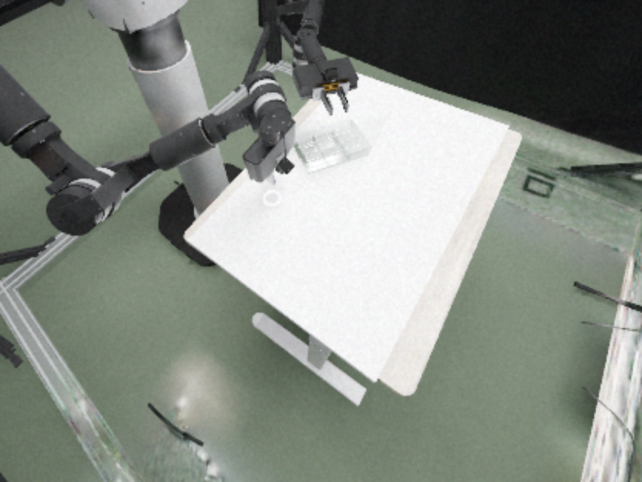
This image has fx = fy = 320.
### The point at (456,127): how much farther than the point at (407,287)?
0.233 m

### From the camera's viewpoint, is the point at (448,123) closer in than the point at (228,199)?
No

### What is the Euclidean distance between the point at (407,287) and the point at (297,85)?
0.524 m

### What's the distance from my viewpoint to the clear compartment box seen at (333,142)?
0.753 m

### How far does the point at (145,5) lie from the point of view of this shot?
0.569 m

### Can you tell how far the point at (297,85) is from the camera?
0.745 m

